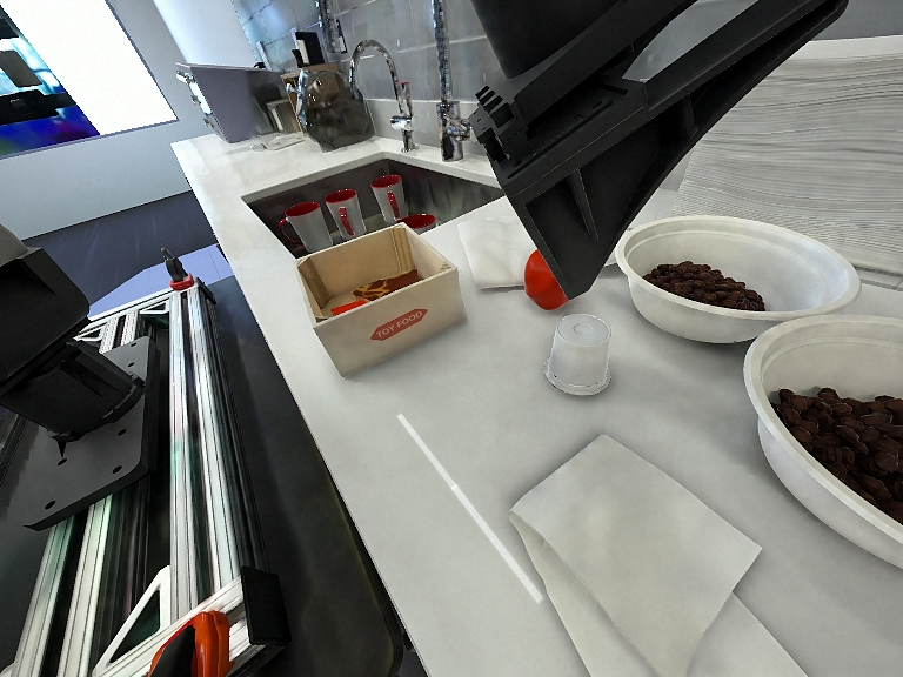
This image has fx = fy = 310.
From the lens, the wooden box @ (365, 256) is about 14 inches away.
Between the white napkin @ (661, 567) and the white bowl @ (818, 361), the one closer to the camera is the white napkin.
